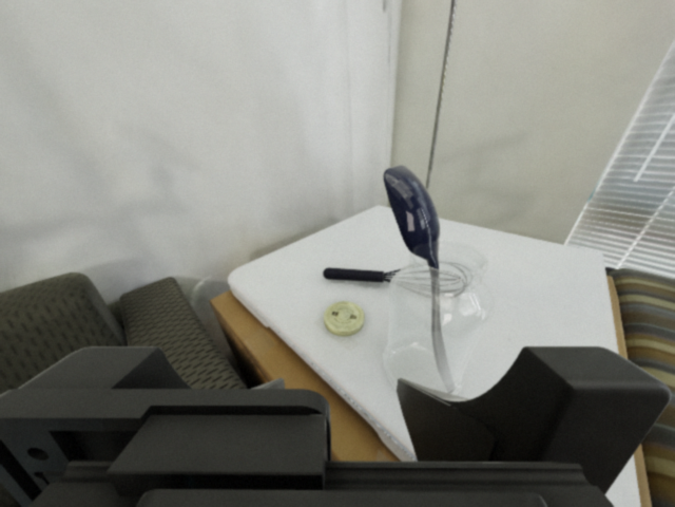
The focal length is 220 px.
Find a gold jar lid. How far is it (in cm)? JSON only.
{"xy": [338, 321], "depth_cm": 33.7}
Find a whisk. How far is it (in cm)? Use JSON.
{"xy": [340, 275], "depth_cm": 42.5}
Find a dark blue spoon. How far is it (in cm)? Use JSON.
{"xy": [399, 187], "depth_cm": 17.5}
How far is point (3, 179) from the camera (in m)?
0.368
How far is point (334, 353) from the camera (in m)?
0.301
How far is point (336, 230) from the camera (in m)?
0.658
